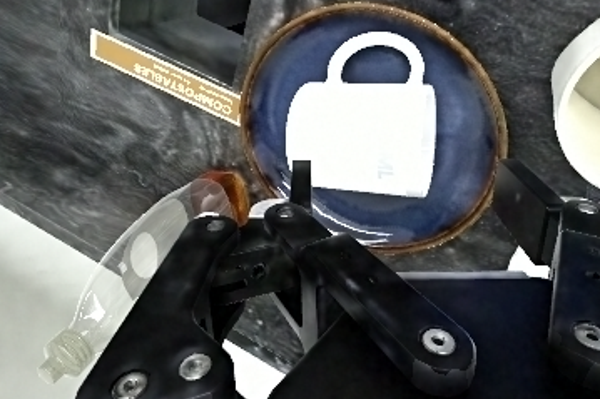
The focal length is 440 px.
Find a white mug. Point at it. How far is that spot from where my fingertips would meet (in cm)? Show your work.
Where the fingertips would meet: at (400, 175), depth ≈ 17.3 cm
White mug: at (383, 136), depth ≈ 28.5 cm
Forward = object depth - fingertip depth = 28.5 - 17.3 = 11.2 cm
Right of the fingertips ≈ 1.0 cm
Down from the fingertips ≈ -1.6 cm
Distance = sqrt(forward^2 + right^2 + down^2) = sqrt(11.2^2 + 1.0^2 + (-1.6)^2) = 11.4 cm
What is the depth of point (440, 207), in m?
0.373
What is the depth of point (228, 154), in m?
0.454
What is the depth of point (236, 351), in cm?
40.7
